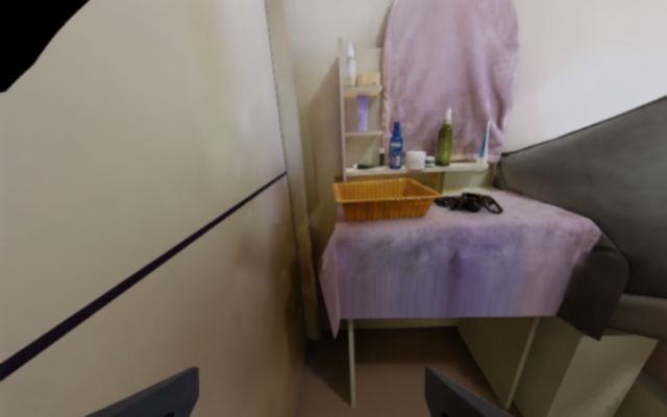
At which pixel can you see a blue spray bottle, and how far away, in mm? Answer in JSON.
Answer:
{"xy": [396, 164], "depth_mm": 705}

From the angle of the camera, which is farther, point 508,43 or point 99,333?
point 508,43

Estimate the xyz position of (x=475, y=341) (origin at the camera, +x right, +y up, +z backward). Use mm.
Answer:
(615, -575, -912)

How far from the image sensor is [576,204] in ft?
1.736

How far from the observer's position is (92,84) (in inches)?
7.09

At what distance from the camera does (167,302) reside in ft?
0.811

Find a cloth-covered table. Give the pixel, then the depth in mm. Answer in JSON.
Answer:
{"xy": [483, 249], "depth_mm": 522}

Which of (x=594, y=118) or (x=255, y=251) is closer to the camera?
(x=255, y=251)

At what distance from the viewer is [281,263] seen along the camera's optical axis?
67.7cm

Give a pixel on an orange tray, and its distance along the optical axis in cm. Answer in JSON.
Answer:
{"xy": [408, 202], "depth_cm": 53.3}

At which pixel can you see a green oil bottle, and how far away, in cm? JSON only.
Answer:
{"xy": [444, 130], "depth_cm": 67.4}

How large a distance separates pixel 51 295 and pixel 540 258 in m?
0.812

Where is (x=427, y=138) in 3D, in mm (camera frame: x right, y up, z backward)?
(333, 249, -745)

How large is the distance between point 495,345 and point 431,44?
1073 mm

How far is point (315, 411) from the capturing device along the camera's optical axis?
779 millimetres

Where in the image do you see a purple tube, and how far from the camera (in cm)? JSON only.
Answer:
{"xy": [361, 105], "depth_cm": 67.5}

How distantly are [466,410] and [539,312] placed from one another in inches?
29.76

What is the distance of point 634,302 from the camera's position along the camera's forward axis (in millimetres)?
461

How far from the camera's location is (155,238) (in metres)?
0.235

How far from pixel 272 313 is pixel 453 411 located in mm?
596

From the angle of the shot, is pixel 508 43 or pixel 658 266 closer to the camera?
pixel 658 266

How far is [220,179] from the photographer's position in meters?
0.361
